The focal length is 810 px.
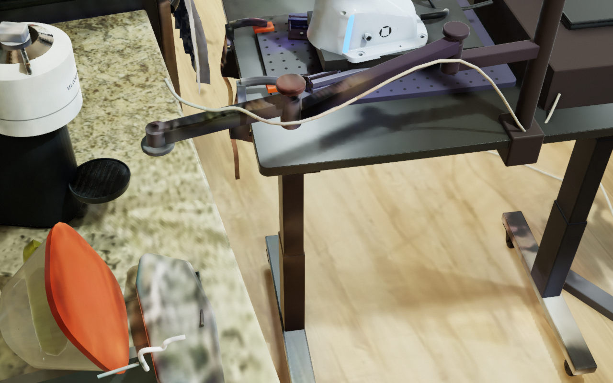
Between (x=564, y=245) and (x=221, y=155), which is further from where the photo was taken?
(x=221, y=155)

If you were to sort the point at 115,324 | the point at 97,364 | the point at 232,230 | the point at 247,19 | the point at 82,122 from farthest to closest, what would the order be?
1. the point at 232,230
2. the point at 247,19
3. the point at 82,122
4. the point at 115,324
5. the point at 97,364

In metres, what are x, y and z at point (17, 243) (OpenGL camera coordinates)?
(-0.440, -0.079, -1.233)

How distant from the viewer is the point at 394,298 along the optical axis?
2249mm

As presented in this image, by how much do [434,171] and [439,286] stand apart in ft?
1.58

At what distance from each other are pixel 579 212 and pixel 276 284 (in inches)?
31.16

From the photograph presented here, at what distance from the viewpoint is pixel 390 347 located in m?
2.13

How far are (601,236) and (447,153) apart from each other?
4.095ft

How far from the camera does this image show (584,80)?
1426mm

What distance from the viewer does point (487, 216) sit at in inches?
97.94

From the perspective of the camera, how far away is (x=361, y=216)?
8.126ft

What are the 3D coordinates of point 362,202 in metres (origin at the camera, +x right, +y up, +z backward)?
(0.175, -0.034, -2.522)

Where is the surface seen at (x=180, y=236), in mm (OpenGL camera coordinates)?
(-195, -69, -1250)

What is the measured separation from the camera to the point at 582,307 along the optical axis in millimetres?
2242

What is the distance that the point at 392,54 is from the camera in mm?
1473

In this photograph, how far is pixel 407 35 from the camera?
149.1 centimetres

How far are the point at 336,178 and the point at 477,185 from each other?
17.64 inches

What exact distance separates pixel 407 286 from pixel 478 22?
2.894ft

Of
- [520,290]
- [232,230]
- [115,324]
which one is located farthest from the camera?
[232,230]

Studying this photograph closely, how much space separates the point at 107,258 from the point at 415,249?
1.32 metres

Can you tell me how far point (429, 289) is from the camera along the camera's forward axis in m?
2.27

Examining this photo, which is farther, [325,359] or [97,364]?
[325,359]

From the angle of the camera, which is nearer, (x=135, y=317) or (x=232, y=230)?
(x=135, y=317)
